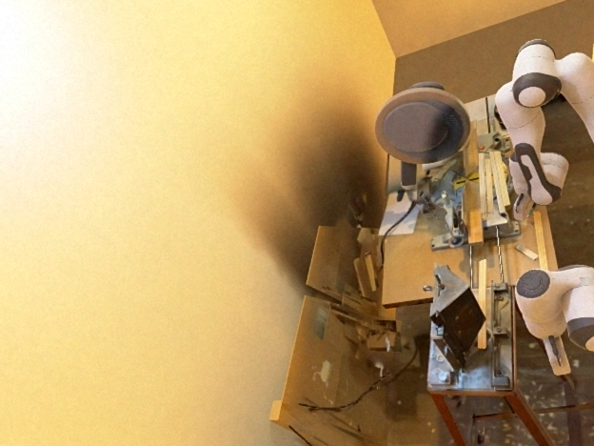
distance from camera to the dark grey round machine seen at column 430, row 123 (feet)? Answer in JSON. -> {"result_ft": 5.8}
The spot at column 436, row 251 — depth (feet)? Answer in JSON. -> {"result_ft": 6.4}
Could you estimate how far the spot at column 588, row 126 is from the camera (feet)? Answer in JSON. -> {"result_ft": 4.7}
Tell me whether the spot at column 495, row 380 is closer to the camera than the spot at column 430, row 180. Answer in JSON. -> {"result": true}
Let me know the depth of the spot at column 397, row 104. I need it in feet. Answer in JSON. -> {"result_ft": 5.7}
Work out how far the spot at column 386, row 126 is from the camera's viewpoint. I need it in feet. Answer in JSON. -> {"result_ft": 5.9}
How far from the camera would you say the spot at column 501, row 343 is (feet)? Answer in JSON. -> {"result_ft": 4.8}
